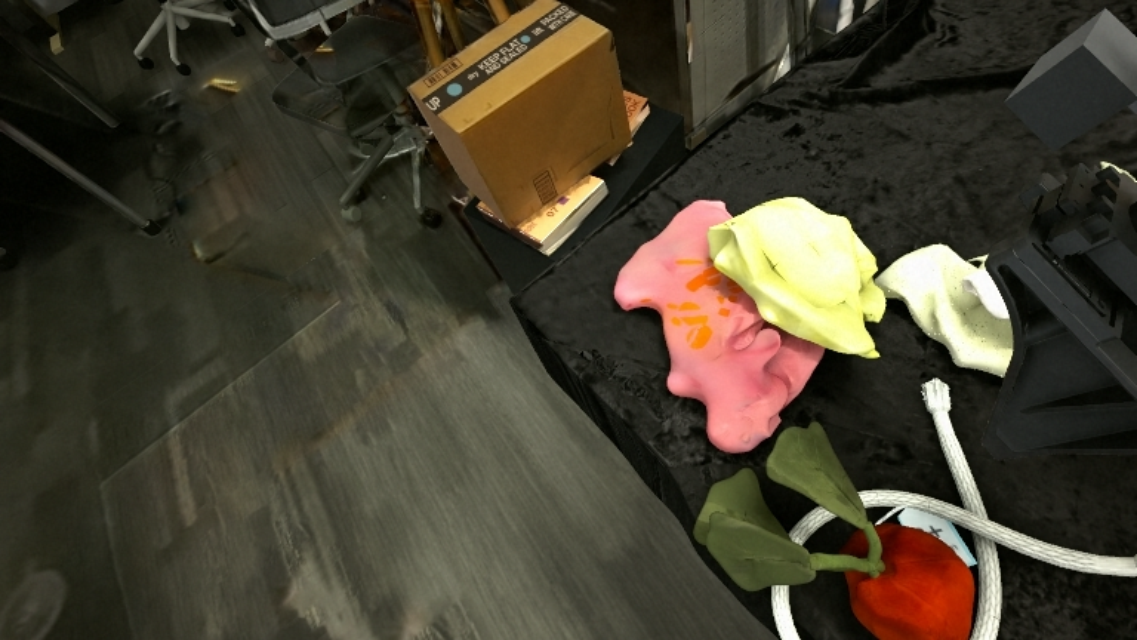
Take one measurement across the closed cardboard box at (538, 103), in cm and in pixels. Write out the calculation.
Real span ≈ 37.8 cm
Endpoints: (451, 163), (615, 52)
Span in the image = √((615 − 451)² + (163 − 52)²) = 198 px
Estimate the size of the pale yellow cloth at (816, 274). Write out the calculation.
Real span ≈ 16.7 cm
Endpoints: (710, 228), (885, 305)
Span in the image = √((885 − 710)² + (305 − 228)²) = 191 px
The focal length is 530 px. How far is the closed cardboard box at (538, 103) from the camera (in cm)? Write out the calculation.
Distance from the camera = focal length × real span ÷ span in the image = 530 × 37.8 ÷ 198 = 101.2 cm
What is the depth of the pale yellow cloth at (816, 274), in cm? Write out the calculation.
Distance from the camera = focal length × real span ÷ span in the image = 530 × 16.7 ÷ 191 = 46.3 cm
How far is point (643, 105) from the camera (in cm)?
122.8
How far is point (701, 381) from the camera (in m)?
0.471
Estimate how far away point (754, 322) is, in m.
0.482
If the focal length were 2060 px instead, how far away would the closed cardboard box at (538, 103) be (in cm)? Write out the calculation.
Distance from the camera = focal length × real span ÷ span in the image = 2060 × 37.8 ÷ 198 = 393.3 cm
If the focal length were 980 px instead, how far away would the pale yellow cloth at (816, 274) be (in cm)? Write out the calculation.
Distance from the camera = focal length × real span ÷ span in the image = 980 × 16.7 ÷ 191 = 85.7 cm
